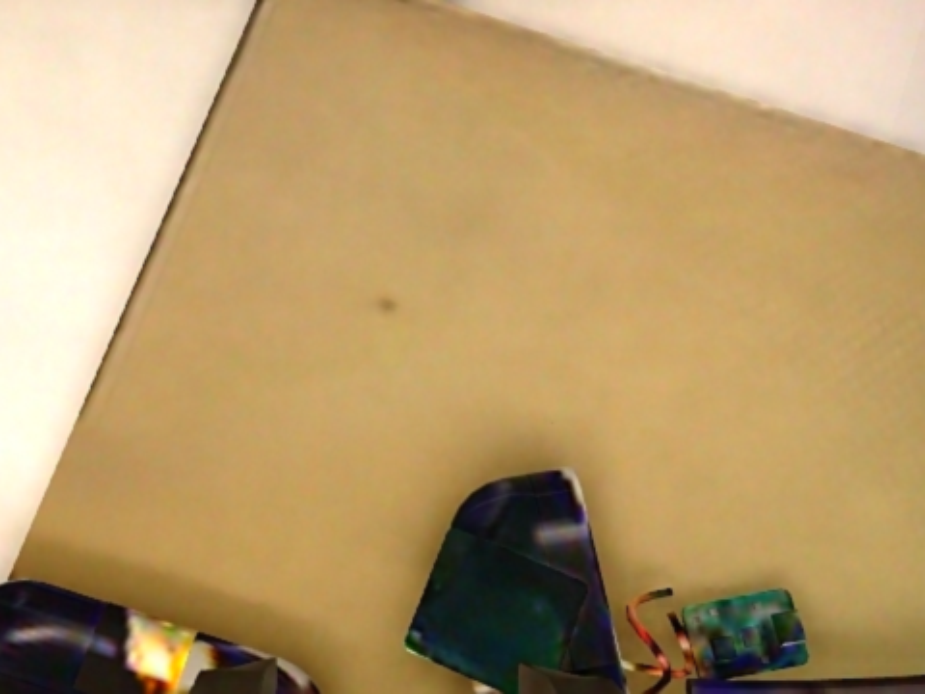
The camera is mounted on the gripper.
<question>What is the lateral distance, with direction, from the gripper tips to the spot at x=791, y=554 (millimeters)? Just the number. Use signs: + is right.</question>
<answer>111</answer>
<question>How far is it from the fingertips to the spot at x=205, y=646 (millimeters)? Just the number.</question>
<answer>63</answer>
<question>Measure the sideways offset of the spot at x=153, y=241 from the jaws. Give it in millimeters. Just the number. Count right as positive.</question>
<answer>-71</answer>
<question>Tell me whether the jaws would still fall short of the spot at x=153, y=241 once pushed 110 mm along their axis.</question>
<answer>nope</answer>
